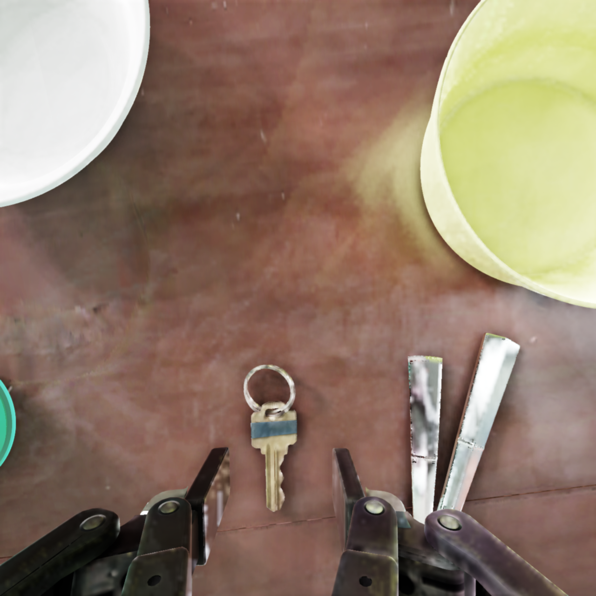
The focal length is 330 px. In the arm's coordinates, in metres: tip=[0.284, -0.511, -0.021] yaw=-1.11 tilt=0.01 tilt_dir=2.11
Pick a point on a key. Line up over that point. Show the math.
Key: at (276, 442)
Going straight down, the gripper lands at: (281, 454)
Error right in the picture ≈ -0.003 m
Error up in the picture ≈ 0.006 m
Picture right, in the arm's axes = (cos(yaw), sin(yaw)) = (cos(-1.11), sin(-1.11)) = (0.445, -0.896)
Picture up, in the arm's axes = (-sin(yaw), cos(yaw)) = (0.896, 0.445)
Move = error right × picture right + error up × picture up = -0.003 × (0.445, -0.896) + 0.006 × (0.896, 0.445) = (0.004, 0.005) m
New position = tip + move = (0.284, -0.511) + (0.004, 0.005) = (0.288, -0.506) m
Distance to move = √(0.004² + 0.005²) = 0.006 m
Already lined up (within 0.02 m)? 0.006 < 0.02, so yes
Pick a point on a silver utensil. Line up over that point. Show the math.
Silver utensil: at (422, 435)
Going straight down, the gripper lands at: (281, 454)
Error right in the picture ≈ 0.063 m
Error up in the picture ≈ 0.010 m
Picture right, in the arm's axes = (cos(yaw), sin(yaw)) = (cos(-1.11), sin(-1.11)) = (0.445, -0.896)
Picture up, in the arm's axes = (-sin(yaw), cos(yaw)) = (0.896, 0.445)
Move = error right × picture right + error up × picture up = 0.063 × (0.445, -0.896) + 0.010 × (0.896, 0.445) = (0.037, -0.052) m
New position = tip + move = (0.284, -0.511) + (0.037, -0.052) = (0.321, -0.563) m
Distance to move = √(0.037² + (-0.052)²) = 0.064 m
Already lined up (within 0.02 m)? 0.064 ≥ 0.02, so no
